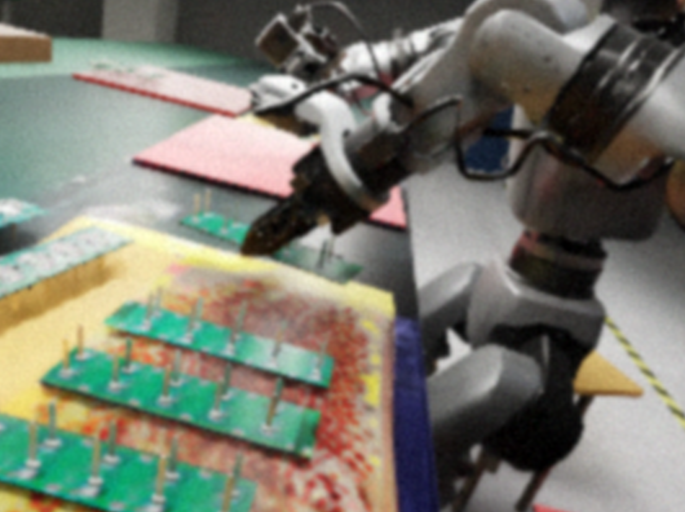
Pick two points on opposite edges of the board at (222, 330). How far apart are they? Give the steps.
Actual size ≈ 15.5 cm
Edges: (124, 302), (333, 362)
Size in the image = √((333 - 124)² + (362 - 302)²) = 217 px
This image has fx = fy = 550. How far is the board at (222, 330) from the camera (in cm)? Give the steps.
Depth = focal length · actual size / size in the image = 550 · 15.5 / 217 = 39.3 cm
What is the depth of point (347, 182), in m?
0.366
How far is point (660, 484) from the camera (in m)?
1.589
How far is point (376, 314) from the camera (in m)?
0.478
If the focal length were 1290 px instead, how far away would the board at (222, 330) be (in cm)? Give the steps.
Depth = focal length · actual size / size in the image = 1290 · 15.5 / 217 = 92.1 cm
